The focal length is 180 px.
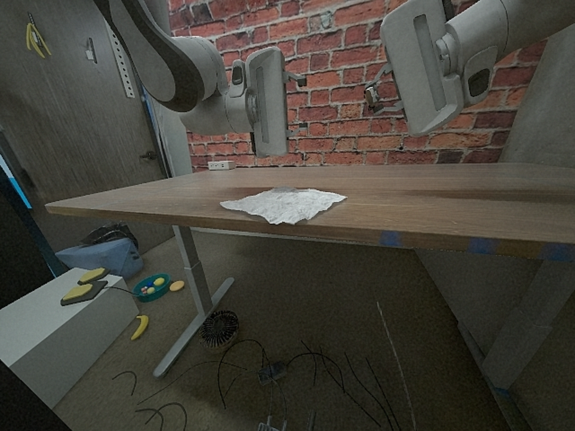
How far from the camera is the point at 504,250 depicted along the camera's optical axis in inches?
8.55

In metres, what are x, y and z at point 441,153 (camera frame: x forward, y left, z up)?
(0.793, -0.683, 0.277)

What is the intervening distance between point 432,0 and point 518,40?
12.9 cm

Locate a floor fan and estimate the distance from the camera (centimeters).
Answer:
(214, 335), 96.0 centimeters

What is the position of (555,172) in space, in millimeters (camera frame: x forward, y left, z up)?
(520, -779, 124)

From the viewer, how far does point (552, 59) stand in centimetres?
65.9

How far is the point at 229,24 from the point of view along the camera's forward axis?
0.86 m

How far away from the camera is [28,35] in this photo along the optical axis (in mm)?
1045

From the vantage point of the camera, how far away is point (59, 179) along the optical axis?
1265 millimetres

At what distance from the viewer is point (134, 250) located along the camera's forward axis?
144.0 cm

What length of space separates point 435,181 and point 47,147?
2.17 meters

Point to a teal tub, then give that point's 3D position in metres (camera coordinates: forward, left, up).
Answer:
[137, 291], at (1.334, 1.116, -0.566)

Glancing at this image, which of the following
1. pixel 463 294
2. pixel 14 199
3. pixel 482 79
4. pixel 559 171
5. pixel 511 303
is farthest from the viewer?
pixel 14 199

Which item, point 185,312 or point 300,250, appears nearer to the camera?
point 185,312

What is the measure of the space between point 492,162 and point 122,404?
186.8 cm

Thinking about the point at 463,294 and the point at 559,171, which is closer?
the point at 559,171

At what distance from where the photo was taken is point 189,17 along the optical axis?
3.019ft

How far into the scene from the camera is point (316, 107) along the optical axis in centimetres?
86.4

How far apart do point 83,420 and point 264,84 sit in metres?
1.38

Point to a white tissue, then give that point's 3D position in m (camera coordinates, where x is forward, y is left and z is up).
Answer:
(268, 203), at (0.372, 0.040, 0.025)
